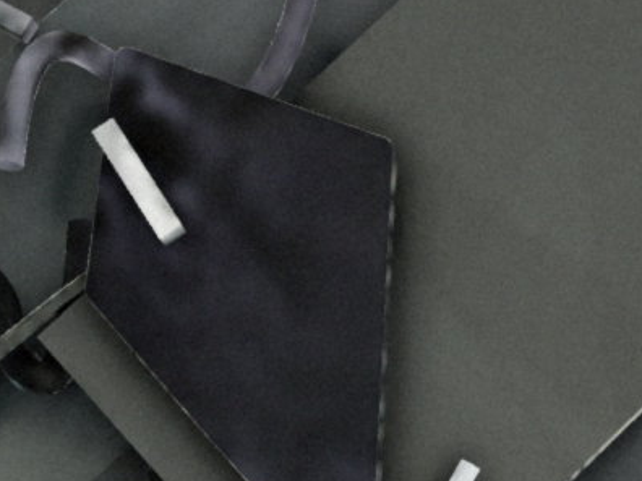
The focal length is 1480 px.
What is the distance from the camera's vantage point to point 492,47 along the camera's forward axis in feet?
1.560

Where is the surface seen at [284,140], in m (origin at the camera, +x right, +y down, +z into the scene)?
(-0.011, -0.031, 0.457)

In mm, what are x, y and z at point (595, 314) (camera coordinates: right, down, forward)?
(81, 22, 448)

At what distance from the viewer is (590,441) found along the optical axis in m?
0.438

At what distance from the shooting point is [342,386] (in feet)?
1.418

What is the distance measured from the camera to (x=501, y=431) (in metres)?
0.442

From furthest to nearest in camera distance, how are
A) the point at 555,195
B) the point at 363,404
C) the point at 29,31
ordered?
the point at 29,31
the point at 555,195
the point at 363,404

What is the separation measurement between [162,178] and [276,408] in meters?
0.081

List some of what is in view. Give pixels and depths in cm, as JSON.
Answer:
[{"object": "bent purple-grey tube", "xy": [34, 65], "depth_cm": 47.9}, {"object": "black angular block", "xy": [219, 324], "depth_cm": 44.2}]

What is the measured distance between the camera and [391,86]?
0.476 meters

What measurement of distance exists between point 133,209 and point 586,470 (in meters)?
0.158

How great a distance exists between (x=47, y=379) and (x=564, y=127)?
18.1 centimetres

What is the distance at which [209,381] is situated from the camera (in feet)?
1.436

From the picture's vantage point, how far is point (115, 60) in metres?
0.473

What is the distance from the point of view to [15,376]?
18.59 inches

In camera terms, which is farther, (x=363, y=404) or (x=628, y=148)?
(x=628, y=148)

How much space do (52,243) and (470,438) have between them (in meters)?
0.155
